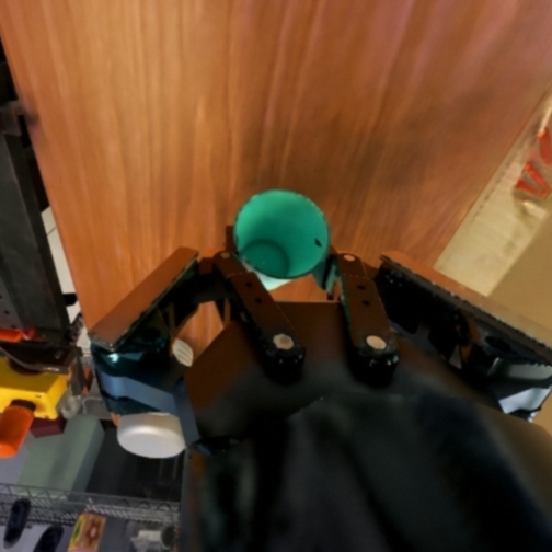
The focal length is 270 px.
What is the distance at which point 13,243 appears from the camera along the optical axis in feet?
0.671

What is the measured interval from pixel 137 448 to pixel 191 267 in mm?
402

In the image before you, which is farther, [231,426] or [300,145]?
[300,145]

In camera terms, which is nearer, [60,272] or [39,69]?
[39,69]

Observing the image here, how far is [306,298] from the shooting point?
0.955 ft

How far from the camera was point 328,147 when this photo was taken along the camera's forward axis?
18.7 centimetres

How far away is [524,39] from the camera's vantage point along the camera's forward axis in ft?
0.540

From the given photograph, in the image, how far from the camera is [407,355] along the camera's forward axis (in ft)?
0.306

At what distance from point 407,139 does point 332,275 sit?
0.411ft

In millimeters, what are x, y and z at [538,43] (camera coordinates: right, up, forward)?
(144, 138, 167)

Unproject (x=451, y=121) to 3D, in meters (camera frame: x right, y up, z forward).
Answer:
(0.110, 0.107, 0.190)

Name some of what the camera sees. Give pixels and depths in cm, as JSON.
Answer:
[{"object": "teal cup", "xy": [264, 223], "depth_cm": 17.7}]

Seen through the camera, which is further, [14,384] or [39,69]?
[14,384]

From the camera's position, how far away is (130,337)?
75 millimetres

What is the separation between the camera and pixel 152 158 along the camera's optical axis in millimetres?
169

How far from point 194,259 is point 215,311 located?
184 mm

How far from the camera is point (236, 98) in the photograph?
0.153 m

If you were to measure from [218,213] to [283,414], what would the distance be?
0.562ft
